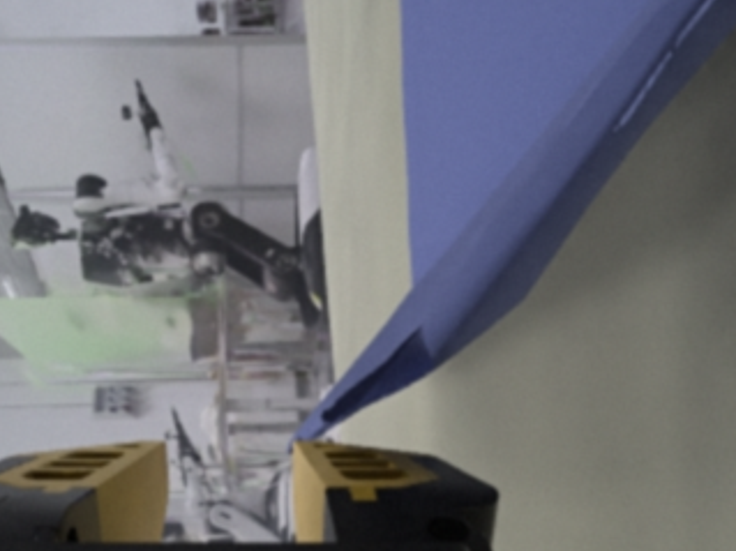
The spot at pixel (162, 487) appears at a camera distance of 16.2 centimeters.
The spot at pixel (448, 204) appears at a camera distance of 45.4 centimeters.
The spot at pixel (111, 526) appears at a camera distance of 11.6 centimeters.
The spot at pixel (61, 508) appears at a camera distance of 9.3 centimeters.
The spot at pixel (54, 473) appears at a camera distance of 12.1 centimeters.
